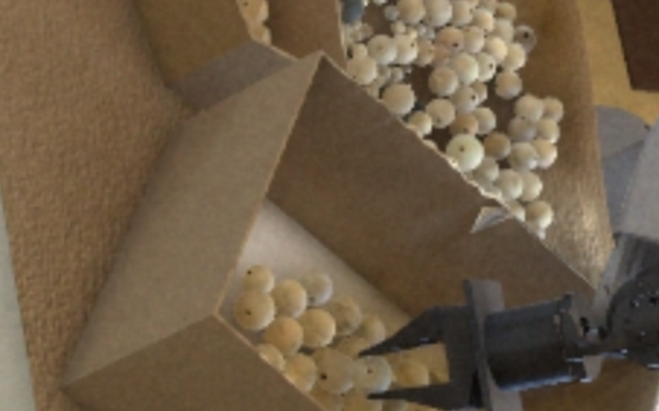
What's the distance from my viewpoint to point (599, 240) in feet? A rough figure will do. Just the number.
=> 8
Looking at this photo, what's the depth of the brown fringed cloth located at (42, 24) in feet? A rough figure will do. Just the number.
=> 6
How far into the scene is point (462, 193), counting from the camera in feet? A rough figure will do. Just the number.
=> 6
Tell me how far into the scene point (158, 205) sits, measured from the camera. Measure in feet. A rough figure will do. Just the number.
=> 6
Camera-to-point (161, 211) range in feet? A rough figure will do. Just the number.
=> 6
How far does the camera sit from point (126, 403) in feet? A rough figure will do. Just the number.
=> 6
